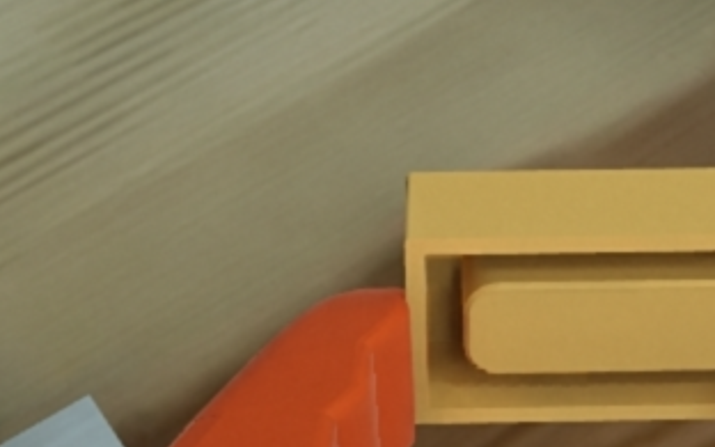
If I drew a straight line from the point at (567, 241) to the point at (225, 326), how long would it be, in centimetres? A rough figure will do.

14

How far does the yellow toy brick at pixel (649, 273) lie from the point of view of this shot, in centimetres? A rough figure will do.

10

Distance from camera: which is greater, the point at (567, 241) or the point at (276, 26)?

point at (276, 26)

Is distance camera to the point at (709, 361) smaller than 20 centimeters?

yes

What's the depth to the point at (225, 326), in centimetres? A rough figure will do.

24

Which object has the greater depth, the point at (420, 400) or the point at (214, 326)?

point at (214, 326)

